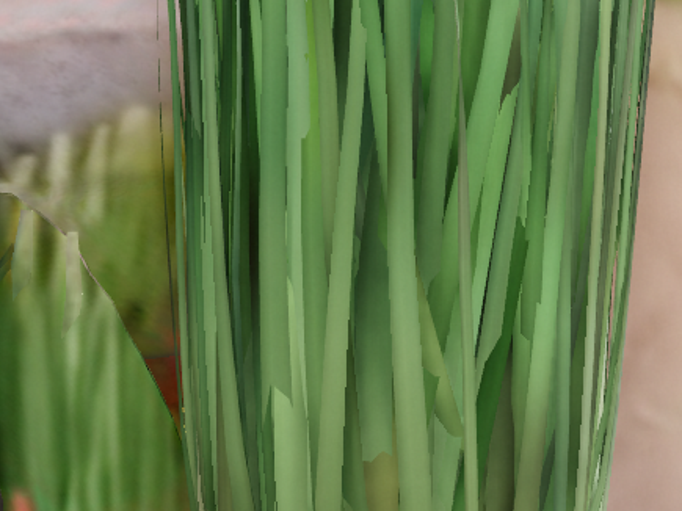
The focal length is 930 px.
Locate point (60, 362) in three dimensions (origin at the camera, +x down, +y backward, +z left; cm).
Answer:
(2.9, -25.5, 7.4)

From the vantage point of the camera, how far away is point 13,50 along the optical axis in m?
0.239

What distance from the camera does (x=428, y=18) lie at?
144 mm

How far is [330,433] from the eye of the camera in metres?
0.115

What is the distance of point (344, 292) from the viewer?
0.120 m

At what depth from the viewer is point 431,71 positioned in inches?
5.38

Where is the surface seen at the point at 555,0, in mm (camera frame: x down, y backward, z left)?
(-37, -140, -32)

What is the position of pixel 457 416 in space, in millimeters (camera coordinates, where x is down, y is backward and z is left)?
(20, -116, -15)

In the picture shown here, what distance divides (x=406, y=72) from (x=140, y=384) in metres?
0.152

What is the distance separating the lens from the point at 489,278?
0.124 meters

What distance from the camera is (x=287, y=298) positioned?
0.403ft

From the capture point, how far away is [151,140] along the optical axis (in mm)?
273

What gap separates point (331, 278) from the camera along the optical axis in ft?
0.399
